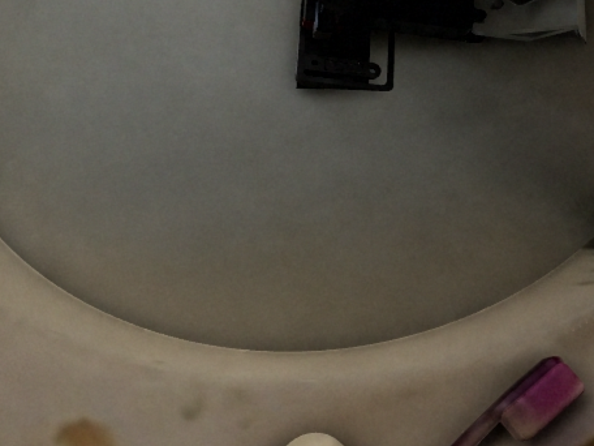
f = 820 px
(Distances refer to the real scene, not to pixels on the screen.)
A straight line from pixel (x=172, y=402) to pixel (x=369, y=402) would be 7 cm long.
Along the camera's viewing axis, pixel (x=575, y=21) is 43 cm out.
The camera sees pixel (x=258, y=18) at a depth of 45 cm.
